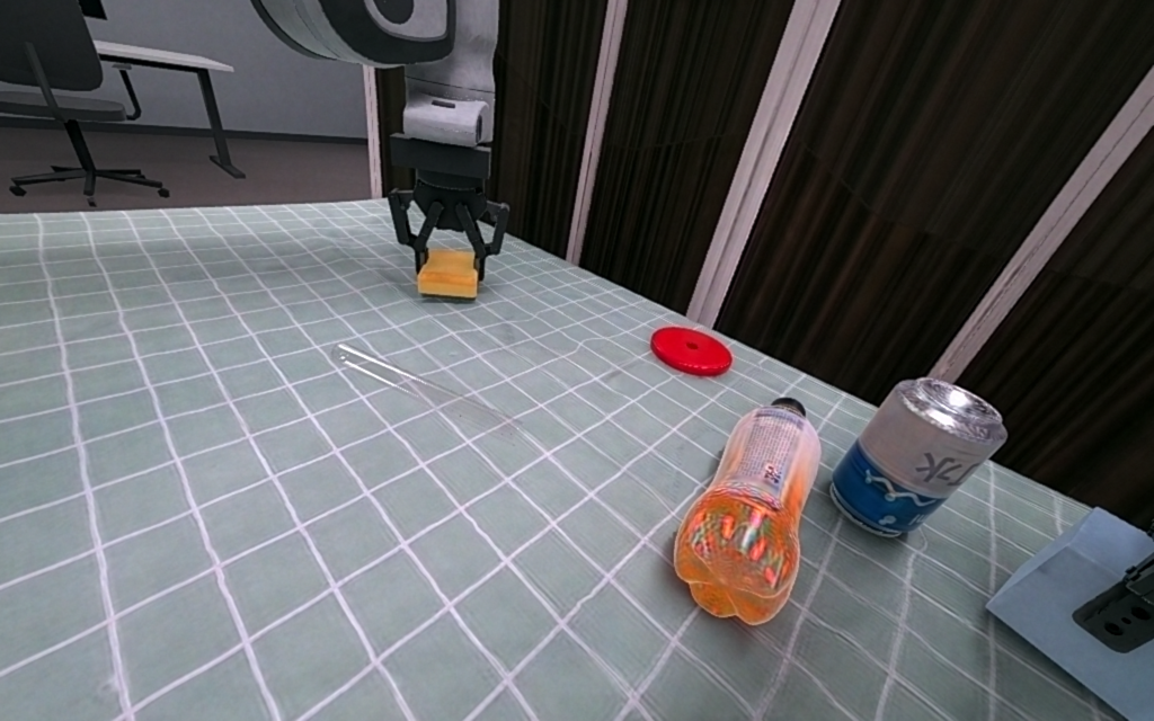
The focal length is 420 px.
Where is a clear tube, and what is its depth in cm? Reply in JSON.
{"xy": [349, 358], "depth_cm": 36.2}
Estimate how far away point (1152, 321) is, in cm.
54.2
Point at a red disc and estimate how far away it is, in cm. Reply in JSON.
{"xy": [693, 345], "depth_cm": 50.6}
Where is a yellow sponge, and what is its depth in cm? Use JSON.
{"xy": [453, 266], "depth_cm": 52.6}
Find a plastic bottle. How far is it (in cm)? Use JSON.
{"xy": [745, 534], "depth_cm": 22.2}
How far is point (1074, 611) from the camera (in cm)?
23.5
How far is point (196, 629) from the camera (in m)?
0.197
